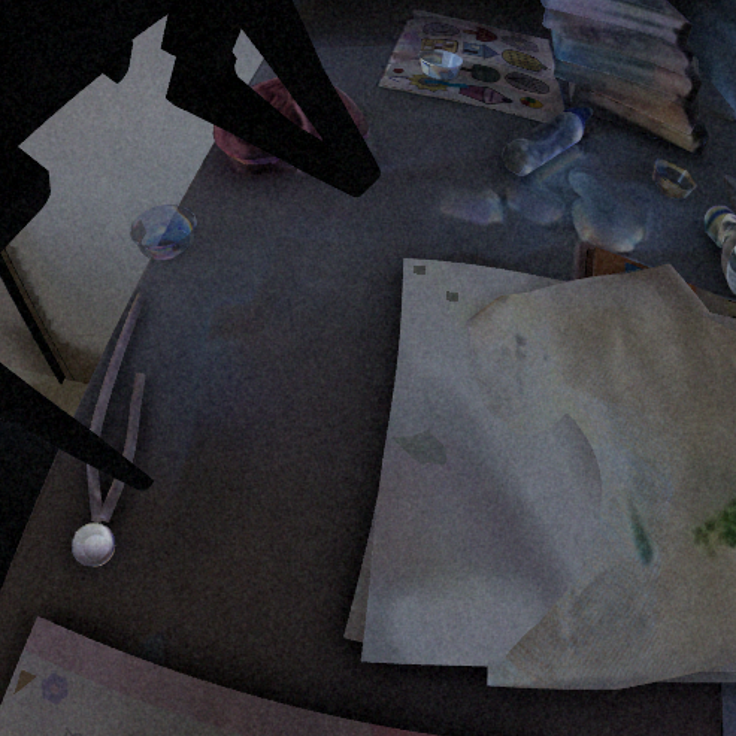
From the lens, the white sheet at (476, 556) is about 8 inches away.
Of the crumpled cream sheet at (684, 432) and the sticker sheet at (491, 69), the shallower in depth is the crumpled cream sheet.
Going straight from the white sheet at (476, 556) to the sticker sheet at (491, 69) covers 19 inches.
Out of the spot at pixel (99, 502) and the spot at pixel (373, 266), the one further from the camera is the spot at pixel (373, 266).
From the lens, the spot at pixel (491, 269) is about 12 inches away.
